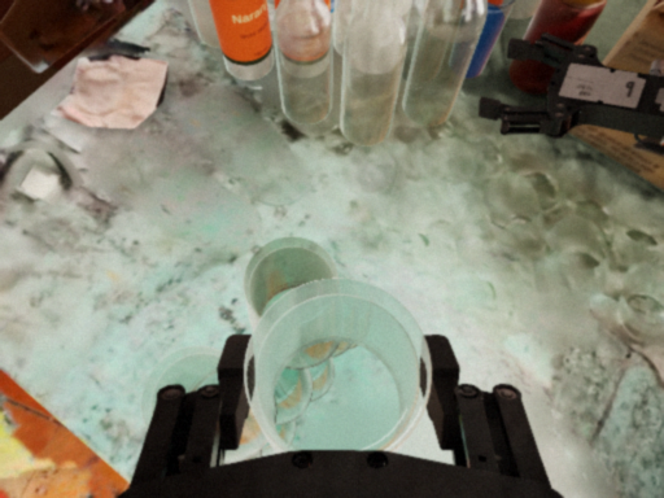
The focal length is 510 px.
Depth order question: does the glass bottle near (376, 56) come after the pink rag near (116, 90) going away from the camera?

No.

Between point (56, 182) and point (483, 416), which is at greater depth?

point (56, 182)

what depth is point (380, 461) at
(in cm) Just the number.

11

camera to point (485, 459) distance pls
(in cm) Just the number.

12

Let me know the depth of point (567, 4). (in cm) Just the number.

60

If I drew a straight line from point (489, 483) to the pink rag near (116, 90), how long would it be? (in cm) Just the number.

75

